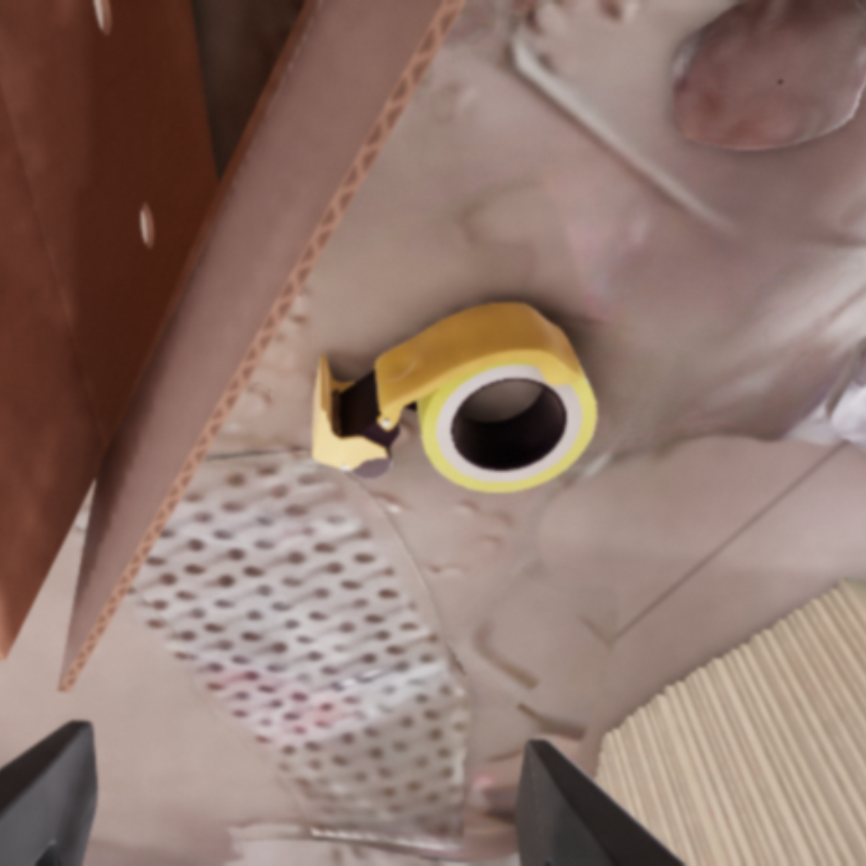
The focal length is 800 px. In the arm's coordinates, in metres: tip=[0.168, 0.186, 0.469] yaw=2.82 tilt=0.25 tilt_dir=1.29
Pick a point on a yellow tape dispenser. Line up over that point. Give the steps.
Yellow tape dispenser: at (450, 363)
Spot straight below the gripper: (344, 90)
Offset right in the picture ≈ 0.067 m
Offset up in the picture ≈ -0.133 m
Picture right, in the arm's axes = (cos(yaw), sin(yaw)) = (cos(2.82), sin(2.82)) = (-0.949, 0.316)
Picture up, in the arm's axes = (-sin(yaw), cos(yaw)) = (-0.316, -0.949)
Move = offset right * picture right + offset up * picture up = 0.067 * (-0.949, 0.316) + (-0.133) * (-0.316, -0.949) = (-0.022, 0.147) m
Goal = tip + move = (0.168, 0.186) + (-0.022, 0.147) = (0.146, 0.333) m
Length of the move = sqrt((-0.022)^2 + 0.147^2) = 0.149 m
Lined up to begin with (within 0.02 m)? 0.149 >= 0.02, so no
